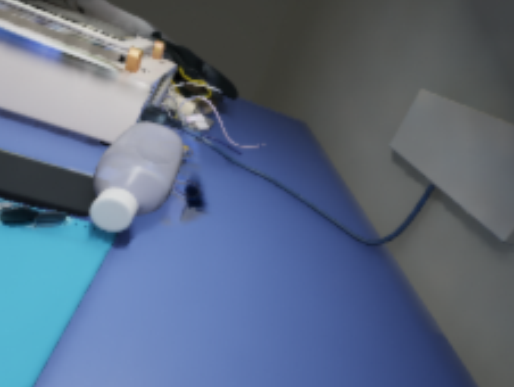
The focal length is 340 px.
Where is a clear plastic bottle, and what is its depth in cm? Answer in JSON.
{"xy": [135, 165], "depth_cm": 27.5}
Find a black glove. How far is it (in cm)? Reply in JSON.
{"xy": [205, 71], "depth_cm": 67.2}
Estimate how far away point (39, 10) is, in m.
0.37
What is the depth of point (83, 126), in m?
0.38
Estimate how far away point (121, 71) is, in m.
0.36
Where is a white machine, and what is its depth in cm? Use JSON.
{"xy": [32, 44], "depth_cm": 34.0}
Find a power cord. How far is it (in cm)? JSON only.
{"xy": [160, 117], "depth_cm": 40.7}
